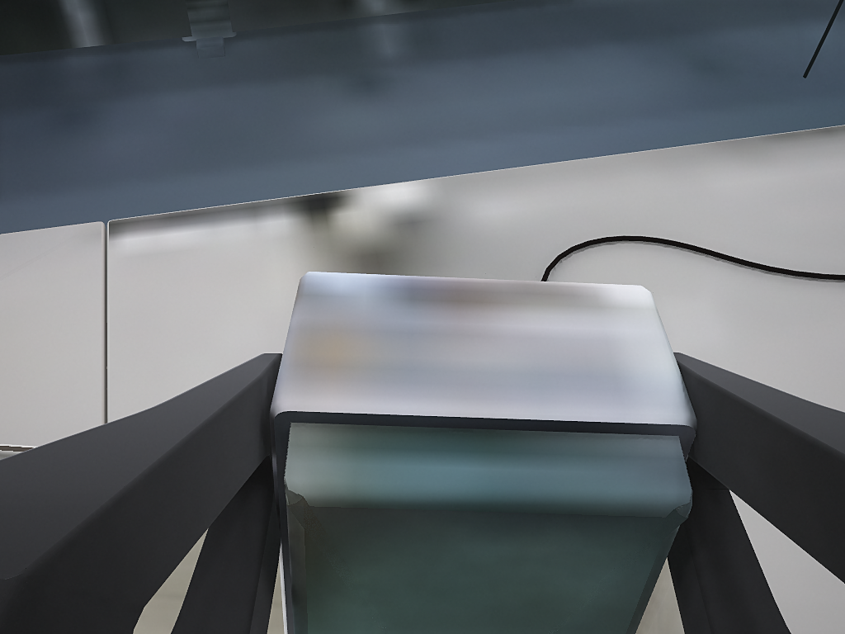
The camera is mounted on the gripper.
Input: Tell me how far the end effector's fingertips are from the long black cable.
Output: 34.2 cm.
